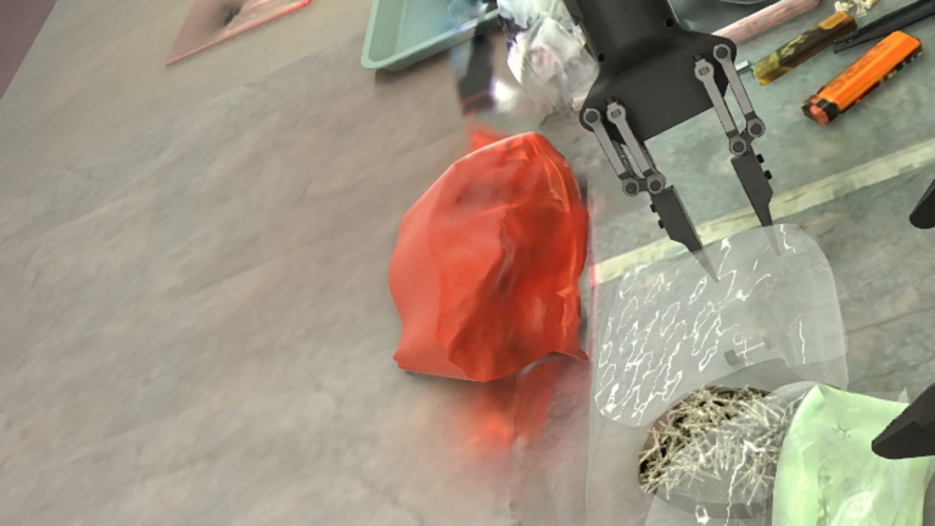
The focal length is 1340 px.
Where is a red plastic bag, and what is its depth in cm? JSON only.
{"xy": [488, 242], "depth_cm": 80.5}
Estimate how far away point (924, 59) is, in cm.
85.2
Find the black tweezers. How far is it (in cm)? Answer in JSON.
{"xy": [907, 11], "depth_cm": 87.5}
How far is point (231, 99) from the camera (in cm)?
134.8
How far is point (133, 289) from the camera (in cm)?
116.8
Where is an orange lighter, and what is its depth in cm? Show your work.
Position in the image: (839, 95)
Opposite edges: (809, 117), (914, 37)
Size in the image = sqrt((914 - 809)**2 + (117 - 37)**2) = 132 px
Real size ~ 8.3 cm
Distance = focal length * real size / size in the image = 1340 * 8.3 / 132 = 84.3 cm
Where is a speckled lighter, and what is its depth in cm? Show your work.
Position in the image: (826, 39)
Opposite edges: (753, 78), (852, 17)
Size in the image = sqrt((852 - 753)**2 + (78 - 17)**2) = 116 px
Real size ~ 7.6 cm
Distance = focal length * real size / size in the image = 1340 * 7.6 / 116 = 87.8 cm
